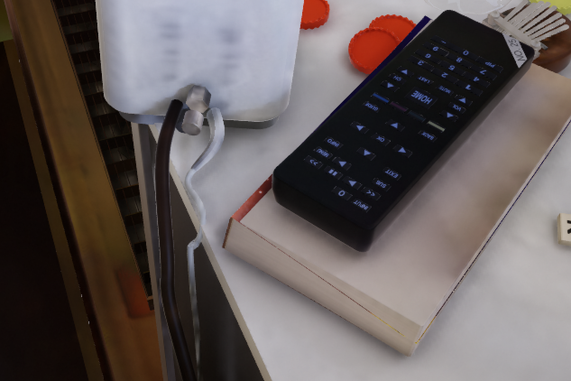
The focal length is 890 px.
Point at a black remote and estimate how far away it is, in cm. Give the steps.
Position in the image: (435, 110)
Opposite edges: (362, 87), (447, 163)
Size in the image = √((447 - 362)² + (163 - 87)²) = 114 px
True size ≈ 5.8 cm
Depth = focal length × true size / size in the image = 890 × 5.8 / 114 = 45.3 cm
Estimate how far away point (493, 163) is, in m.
0.449
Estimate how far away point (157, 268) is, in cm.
68.1
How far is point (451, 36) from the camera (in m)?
0.474
